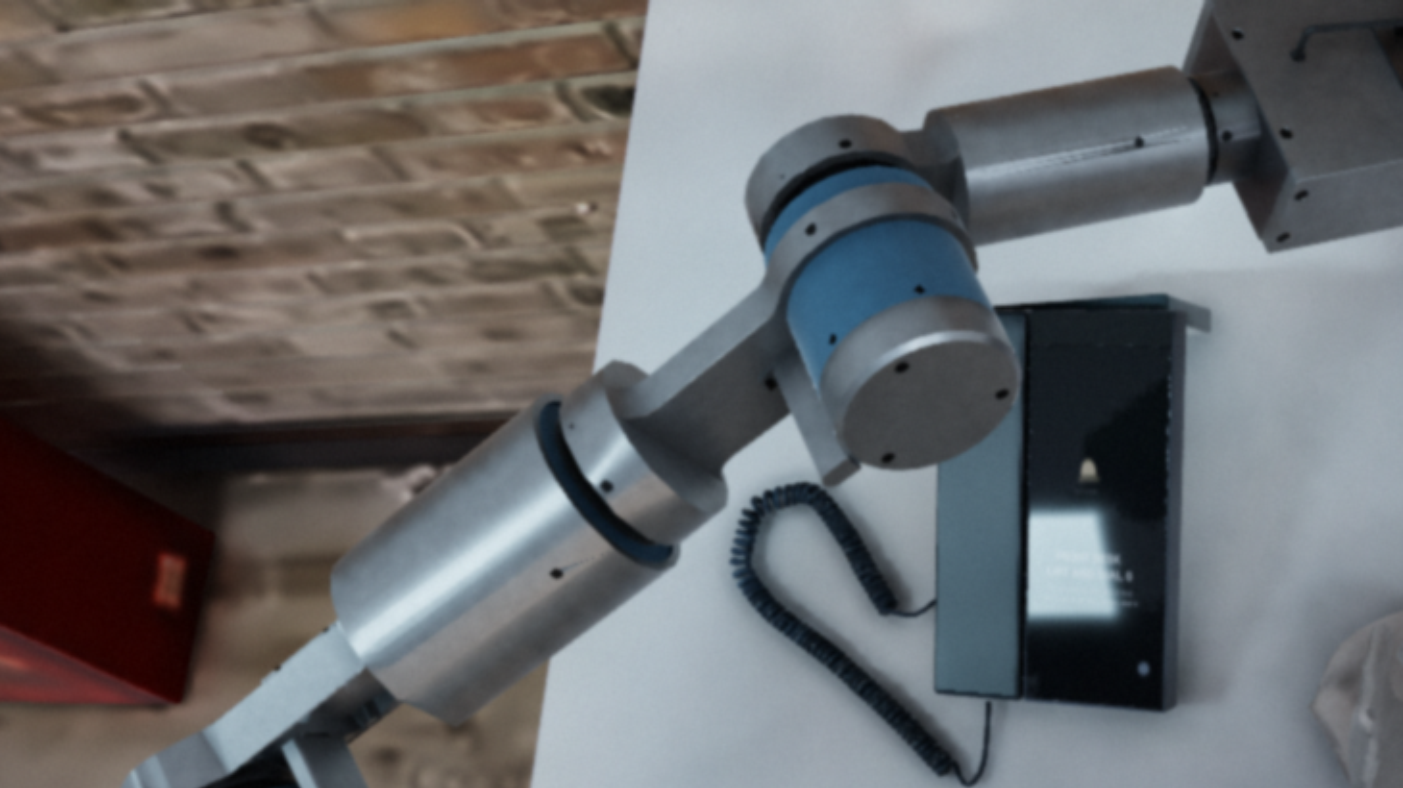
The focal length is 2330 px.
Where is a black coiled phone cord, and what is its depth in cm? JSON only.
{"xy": [792, 625], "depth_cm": 121.2}
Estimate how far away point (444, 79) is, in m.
1.571
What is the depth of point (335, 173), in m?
1.731
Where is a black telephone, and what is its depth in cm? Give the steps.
Position in the image: (1119, 596)
Endpoints: (1100, 298), (1129, 710)
Size in pixels = √((1129 − 1100)² + (710 − 298)²) = 413 px
True size ≈ 19.6 cm
Depth = focal length × true size / size in pixels = 2330 × 19.6 / 413 = 110.6 cm
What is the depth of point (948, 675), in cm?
115.0
